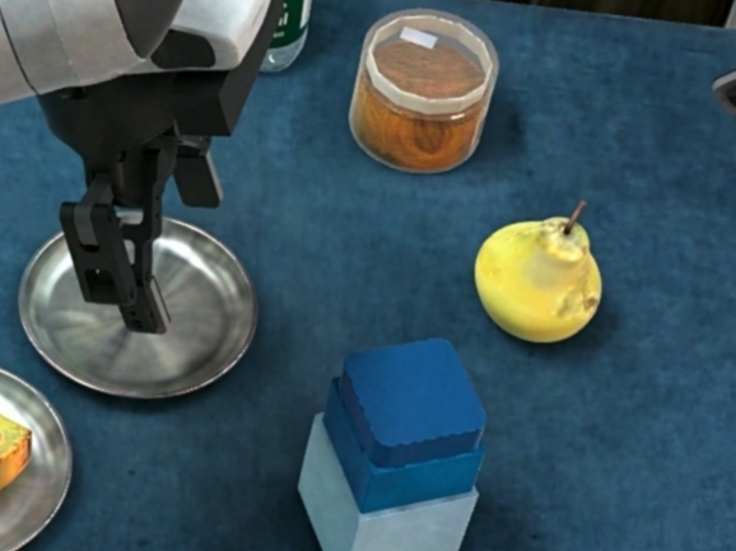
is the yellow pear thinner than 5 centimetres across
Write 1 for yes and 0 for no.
0
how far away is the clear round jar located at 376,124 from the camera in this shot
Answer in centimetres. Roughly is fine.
roughly 130 centimetres
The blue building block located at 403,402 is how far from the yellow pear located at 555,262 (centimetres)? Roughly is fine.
roughly 19 centimetres
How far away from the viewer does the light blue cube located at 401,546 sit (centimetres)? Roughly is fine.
roughly 110 centimetres
